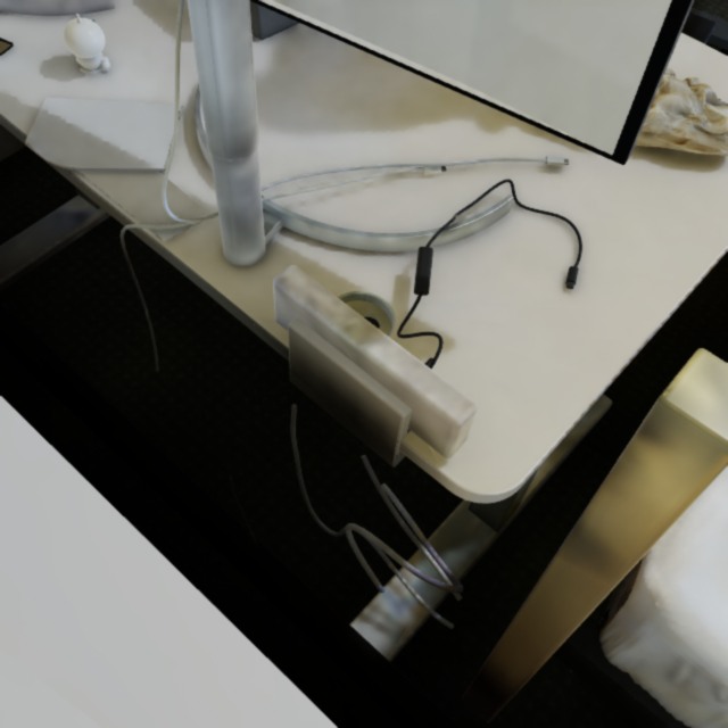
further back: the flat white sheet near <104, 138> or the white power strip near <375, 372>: The flat white sheet.
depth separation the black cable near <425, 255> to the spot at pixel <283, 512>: 73.1cm.
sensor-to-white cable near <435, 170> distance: 91.1cm.
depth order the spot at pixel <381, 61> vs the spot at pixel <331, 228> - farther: The spot at pixel <381, 61>.
